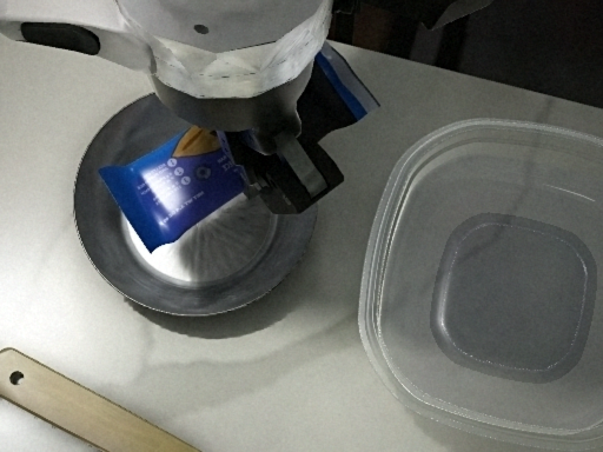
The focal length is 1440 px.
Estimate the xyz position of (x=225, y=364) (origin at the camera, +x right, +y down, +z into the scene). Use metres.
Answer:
(-0.042, 0.076, 0.790)

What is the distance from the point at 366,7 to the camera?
1.85 meters

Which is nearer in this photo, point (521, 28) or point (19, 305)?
point (19, 305)

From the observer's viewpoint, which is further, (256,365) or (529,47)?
(529,47)

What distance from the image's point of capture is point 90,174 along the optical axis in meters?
0.80

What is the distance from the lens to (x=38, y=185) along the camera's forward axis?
0.82 m

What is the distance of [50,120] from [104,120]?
0.102ft

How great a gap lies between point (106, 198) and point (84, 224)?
0.03 meters

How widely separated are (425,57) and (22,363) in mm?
1129

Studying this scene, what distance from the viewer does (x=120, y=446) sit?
2.518 feet

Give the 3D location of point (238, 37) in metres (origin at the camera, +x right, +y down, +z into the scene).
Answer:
(-0.022, -0.067, 0.510)

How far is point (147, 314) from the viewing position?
79.7cm

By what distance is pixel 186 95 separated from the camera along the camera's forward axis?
584 mm

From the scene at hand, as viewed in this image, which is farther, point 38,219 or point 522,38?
point 522,38

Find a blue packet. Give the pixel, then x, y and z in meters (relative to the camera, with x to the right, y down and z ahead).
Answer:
(193,181), at (-0.054, -0.022, 0.727)

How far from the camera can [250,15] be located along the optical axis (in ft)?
1.65

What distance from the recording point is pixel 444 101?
0.84 m

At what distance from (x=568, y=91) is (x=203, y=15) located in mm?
1372
